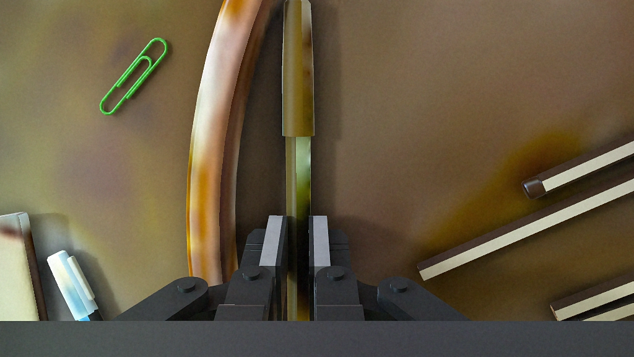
[request] Please determine whether the green paper clip at [135, 87] is closer to the camera than the striped pencil at [620, 147].
[reply] No.
[request] Pick the nearer of the spot at [71, 33] and the spot at [204, 92].
[reply] The spot at [204, 92].
[request] The striped pencil at [620, 147] is how far from the green paper clip at [135, 87]?
[reply] ~186 mm.
[request] Which one is more distant from the lens: the spot at [46, 142] or the spot at [427, 42]?
[reply] The spot at [46, 142].
[request] How much distance separates the camera from the spot at [491, 78]?
[reply] ~201 mm.
[request] what is distance of the spot at [281, 180] to the camera
[reply] ~216 mm.
[request] i need the depth for the spot at [527, 308]
[reply] ~211 mm.
[request] What distance is there between the spot at [71, 33] and the spot at [46, 142]?
[reply] ~48 mm.
